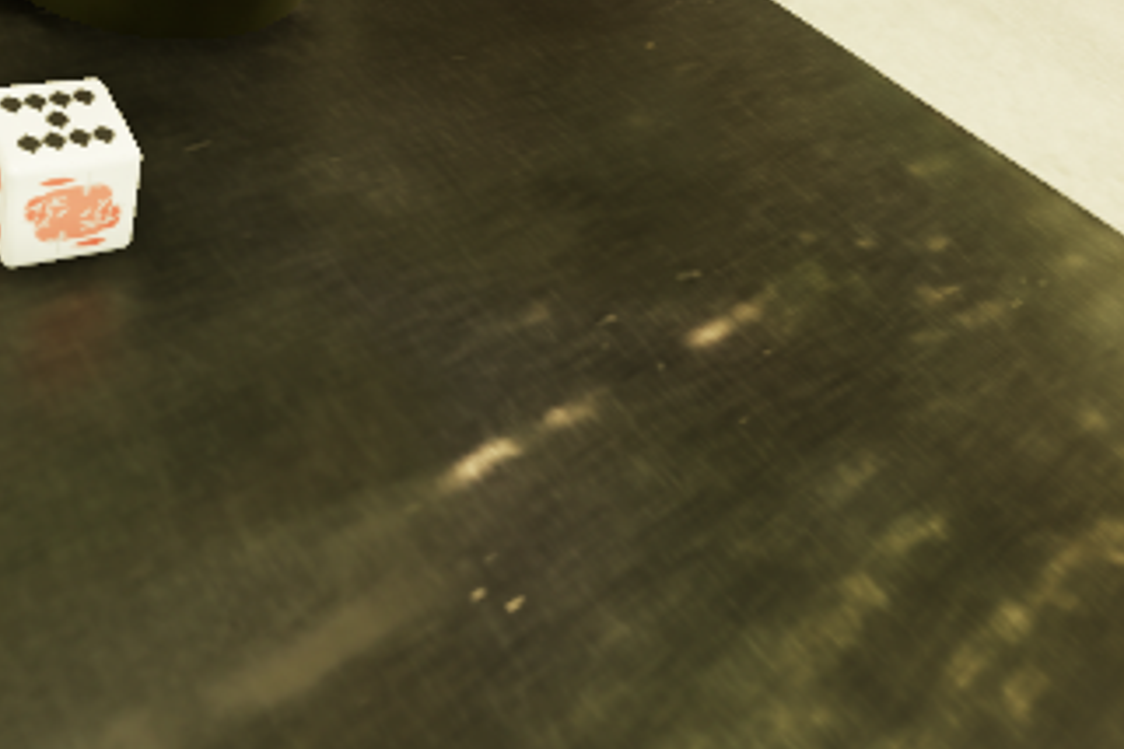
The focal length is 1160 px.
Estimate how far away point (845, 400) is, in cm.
16.1
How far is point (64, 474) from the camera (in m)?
0.12
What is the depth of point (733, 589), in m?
0.13
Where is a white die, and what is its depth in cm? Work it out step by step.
Pixel: (26, 166)
Opposite edges: (47, 84), (64, 258)
Apparent size = √((64 - 47)² + (258 - 84)²) = 175 px
True size ≈ 2.1 cm
Depth = focal length × true size / apparent size = 1160 × 2.1 / 175 = 13.9 cm
